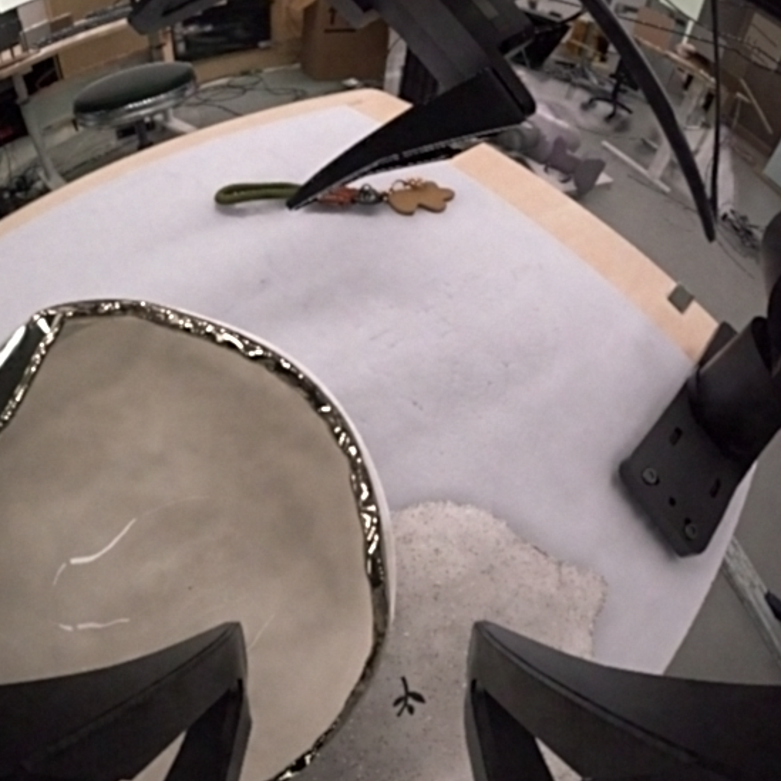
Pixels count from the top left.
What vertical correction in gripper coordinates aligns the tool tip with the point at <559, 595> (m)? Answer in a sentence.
The up/down move of the end effector in its own frame that lines it up with the point at <559, 595> is 0.033 m down.
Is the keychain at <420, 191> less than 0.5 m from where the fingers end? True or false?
True.
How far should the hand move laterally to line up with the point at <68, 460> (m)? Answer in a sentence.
The left/right displacement of the point at <68, 460> relative to the tool tip is 0.105 m to the left.
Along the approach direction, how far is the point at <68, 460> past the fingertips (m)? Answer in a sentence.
The forward distance from the fingertips along the tool axis to the point at <68, 460> is 0.063 m.
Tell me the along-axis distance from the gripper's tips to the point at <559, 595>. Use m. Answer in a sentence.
Moving straight along its axis, the tool tip reaches the level of the point at <559, 595> after 0.063 m.
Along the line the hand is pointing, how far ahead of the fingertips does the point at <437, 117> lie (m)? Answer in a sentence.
The gripper's remaining advance to be level with the point at <437, 117> is 0.045 m.
